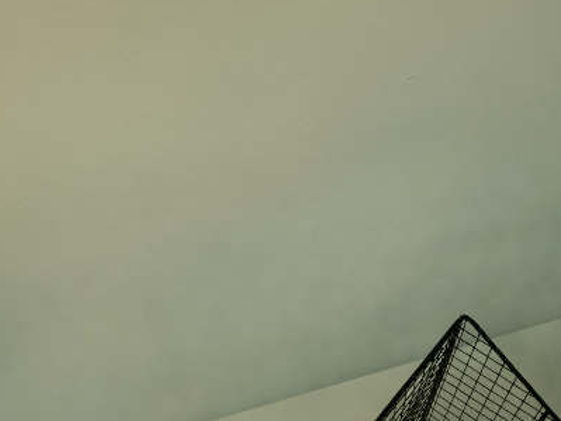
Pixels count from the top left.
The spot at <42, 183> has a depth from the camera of 37.1 centimetres.
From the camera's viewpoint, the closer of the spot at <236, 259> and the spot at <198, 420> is the spot at <236, 259>.
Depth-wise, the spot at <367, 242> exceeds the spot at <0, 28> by 20.8 centimetres.
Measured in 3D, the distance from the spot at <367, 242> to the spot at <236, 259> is 11.7 centimetres.
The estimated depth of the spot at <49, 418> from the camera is 54.3 centimetres.
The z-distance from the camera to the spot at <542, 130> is 48.3 centimetres.
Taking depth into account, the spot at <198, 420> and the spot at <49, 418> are 15.8 centimetres apart.
